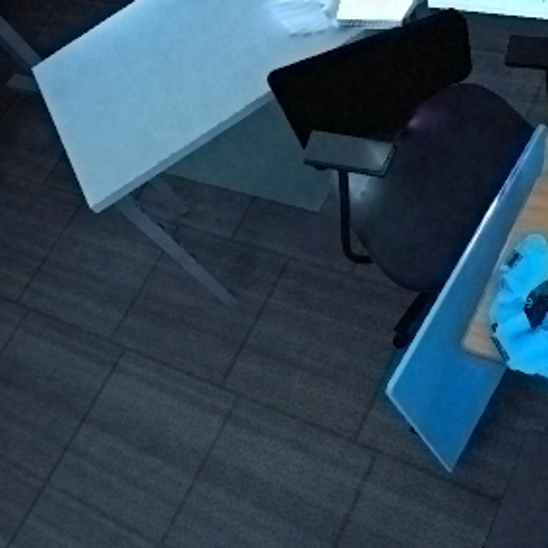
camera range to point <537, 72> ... 189 cm.
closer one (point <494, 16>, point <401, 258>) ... Point <401, 258>.
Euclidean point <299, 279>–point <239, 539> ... 84 cm.
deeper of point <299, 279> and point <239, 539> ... Point <299, 279>.
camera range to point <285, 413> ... 165 cm.
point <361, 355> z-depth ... 163 cm.
